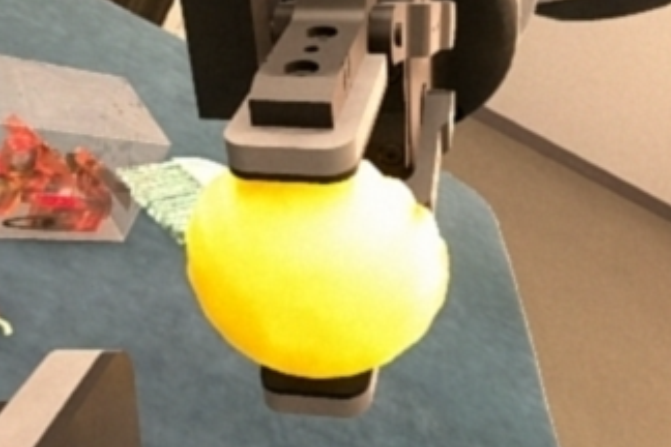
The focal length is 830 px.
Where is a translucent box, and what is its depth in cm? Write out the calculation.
Position in the image: (73, 139)
Edge pixels: (26, 237), (58, 66)
Size in the image = √((58 − 26)² + (237 − 66)²) = 174 px
Actual size ≈ 10.8 cm
Distance from the camera = focal length × actual size / size in the image = 830 × 10.8 / 174 = 51.5 cm
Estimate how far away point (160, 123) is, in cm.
70.7
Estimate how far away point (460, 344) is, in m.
0.652
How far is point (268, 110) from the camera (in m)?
0.136
